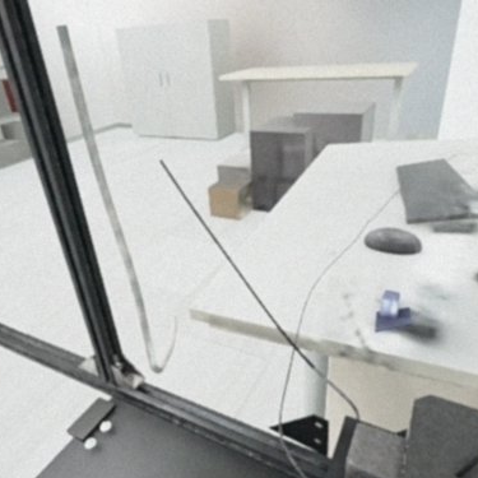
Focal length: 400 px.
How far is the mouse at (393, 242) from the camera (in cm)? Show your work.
Real size ≈ 5.0 cm
Endpoints: (393, 226), (393, 254)
Apparent size = 254 - 226 = 28 px
Depth = focal length * real size / apparent size = 400 * 5.0 / 28 = 71.4 cm
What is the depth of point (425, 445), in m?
0.270
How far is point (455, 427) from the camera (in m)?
0.280
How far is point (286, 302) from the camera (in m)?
0.606
